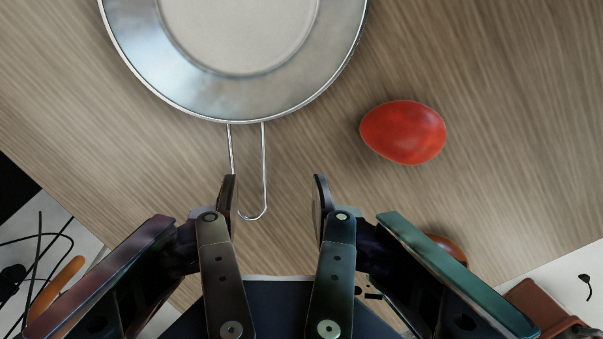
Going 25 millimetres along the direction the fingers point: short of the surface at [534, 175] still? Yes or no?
yes
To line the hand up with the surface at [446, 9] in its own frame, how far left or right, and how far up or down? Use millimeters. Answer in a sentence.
Move the gripper 100 millimetres to the right and 90 millimetres up.
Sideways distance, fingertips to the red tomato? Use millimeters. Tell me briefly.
Best guess: 81 millimetres to the right.
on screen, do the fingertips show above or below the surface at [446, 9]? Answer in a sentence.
In the image, the fingertips are below the surface at [446, 9].
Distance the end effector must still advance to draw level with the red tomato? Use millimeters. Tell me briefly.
That'd be 14 millimetres.
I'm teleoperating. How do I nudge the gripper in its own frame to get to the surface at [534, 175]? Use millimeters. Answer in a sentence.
The gripper should go 186 millimetres to the right, 19 millimetres down and 53 millimetres forward.
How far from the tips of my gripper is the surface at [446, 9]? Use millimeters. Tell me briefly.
About 144 millimetres from the surface at [446, 9].
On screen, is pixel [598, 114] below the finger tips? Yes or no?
No.
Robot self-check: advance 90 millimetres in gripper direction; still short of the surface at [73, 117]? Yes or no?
no
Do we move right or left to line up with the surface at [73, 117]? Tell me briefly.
Left, I think.
